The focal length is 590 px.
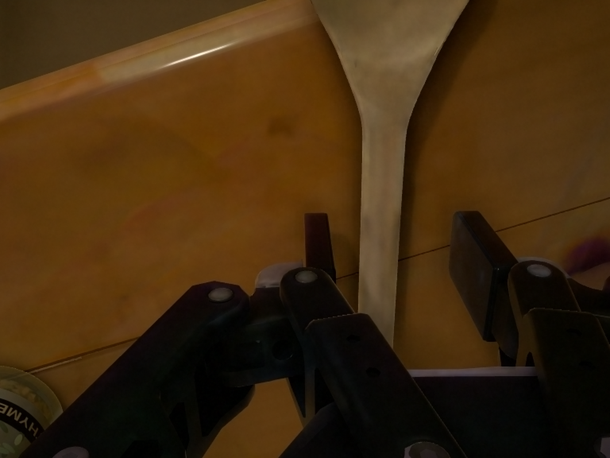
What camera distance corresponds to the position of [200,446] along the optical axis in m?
0.112

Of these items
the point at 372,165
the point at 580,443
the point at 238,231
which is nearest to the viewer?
the point at 580,443

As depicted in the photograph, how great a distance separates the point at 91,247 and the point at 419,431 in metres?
0.133

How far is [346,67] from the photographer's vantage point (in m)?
0.152

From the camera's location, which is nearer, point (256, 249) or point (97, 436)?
point (97, 436)

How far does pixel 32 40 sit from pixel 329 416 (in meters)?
0.382

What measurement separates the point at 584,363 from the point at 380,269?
0.279 feet

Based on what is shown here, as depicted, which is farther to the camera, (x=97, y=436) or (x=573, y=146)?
(x=573, y=146)

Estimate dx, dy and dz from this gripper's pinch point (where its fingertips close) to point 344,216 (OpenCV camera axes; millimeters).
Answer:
(-12, -7, 8)

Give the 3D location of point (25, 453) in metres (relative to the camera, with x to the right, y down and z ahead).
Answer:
(-0.039, 0.031, 0.082)

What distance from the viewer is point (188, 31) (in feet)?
0.546

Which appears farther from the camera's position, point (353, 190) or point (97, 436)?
point (353, 190)

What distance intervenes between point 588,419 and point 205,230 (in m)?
0.126

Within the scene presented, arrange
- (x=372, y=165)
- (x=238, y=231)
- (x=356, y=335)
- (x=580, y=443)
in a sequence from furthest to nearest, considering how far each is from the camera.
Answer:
(x=238, y=231)
(x=372, y=165)
(x=356, y=335)
(x=580, y=443)

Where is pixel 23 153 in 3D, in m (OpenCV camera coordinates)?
(-0.082, -0.022, 0.170)

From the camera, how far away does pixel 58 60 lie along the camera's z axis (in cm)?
39.6

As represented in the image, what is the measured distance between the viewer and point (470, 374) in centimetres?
10.2

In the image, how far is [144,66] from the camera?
0.165 m

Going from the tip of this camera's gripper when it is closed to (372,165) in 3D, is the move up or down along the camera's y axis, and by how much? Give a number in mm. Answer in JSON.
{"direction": "up", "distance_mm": 20}

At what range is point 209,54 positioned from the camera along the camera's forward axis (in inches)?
6.42

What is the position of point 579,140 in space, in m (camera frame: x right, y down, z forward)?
(0.083, -0.027, 0.178)

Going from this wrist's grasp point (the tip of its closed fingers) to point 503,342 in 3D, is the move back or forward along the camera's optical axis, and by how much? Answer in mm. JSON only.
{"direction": "back", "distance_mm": 39}

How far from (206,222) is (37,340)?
2.81 inches

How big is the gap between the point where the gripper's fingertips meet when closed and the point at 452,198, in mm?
26

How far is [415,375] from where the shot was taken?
0.102 m

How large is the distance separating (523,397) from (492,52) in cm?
10.6

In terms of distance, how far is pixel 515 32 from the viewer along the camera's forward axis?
164mm
